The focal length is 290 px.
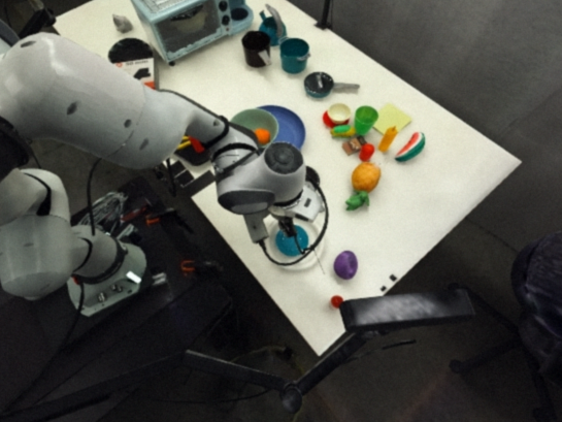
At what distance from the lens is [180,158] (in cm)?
97.1

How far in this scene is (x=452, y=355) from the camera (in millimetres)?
1456

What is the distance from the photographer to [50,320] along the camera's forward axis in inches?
31.10

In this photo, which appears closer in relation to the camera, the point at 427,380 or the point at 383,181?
the point at 383,181

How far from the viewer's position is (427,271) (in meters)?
1.612

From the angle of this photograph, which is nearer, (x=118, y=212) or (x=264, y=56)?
(x=118, y=212)

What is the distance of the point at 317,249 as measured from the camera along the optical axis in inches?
34.01

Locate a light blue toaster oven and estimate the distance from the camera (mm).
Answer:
(220, 9), 1104 mm

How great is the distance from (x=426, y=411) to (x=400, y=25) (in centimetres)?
170.9

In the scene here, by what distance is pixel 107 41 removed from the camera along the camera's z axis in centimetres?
124.6

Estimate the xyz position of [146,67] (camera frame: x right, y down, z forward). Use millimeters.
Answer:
(-526, -561, 1101)

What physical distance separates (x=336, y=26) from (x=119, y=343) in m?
1.647

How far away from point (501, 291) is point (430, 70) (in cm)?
118.4

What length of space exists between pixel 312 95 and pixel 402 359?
129.7cm

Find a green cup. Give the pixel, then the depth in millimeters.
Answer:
(363, 126), 967 millimeters

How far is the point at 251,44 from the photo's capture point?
1.173m

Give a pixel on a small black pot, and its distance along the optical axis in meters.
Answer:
[253,40], 1.161 meters

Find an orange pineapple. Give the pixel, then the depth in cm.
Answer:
(362, 176), 88.7 cm

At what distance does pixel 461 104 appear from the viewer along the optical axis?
4.146ft

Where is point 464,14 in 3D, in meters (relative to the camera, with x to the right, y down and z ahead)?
(0.654, -0.702, 1.043)

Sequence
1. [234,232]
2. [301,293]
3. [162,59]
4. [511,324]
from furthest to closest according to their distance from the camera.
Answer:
[511,324] → [162,59] → [234,232] → [301,293]

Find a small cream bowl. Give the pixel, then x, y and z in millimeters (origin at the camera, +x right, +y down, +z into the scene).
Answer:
[337, 112], at (205, -359, 1059)
